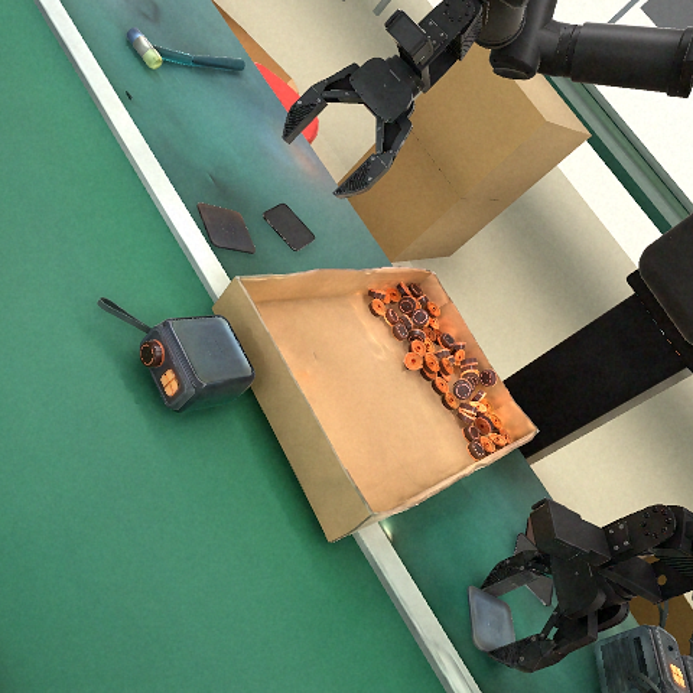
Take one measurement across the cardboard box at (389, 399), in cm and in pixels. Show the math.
Real size: about 32.5 cm
Edges: (323, 268), (437, 493)
Size in pixels = sqrt((437 - 323)^2 + (493 - 268)^2) = 252 px
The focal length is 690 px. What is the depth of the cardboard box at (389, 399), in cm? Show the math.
Distance = focal length * real size / size in pixels = 690 * 32.5 / 252 = 89.0 cm
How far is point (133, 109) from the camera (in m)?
0.94
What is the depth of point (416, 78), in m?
0.82
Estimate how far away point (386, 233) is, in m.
2.83
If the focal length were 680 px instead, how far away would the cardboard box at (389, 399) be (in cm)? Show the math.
Distance = focal length * real size / size in pixels = 680 * 32.5 / 252 = 87.7 cm
